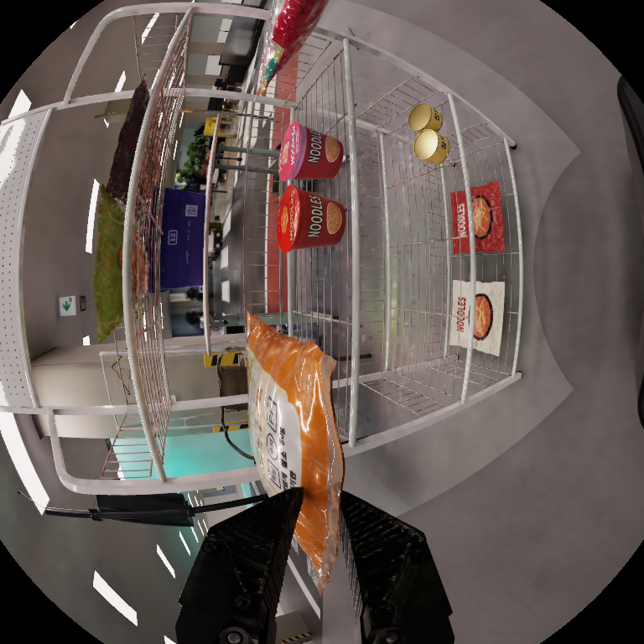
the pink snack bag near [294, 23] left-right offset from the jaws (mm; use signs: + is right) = -22
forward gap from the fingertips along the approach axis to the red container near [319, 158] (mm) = 238
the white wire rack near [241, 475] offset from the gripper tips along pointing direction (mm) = 155
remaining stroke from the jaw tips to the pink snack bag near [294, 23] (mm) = 55
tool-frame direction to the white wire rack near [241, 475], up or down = down
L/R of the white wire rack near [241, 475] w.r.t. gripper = left
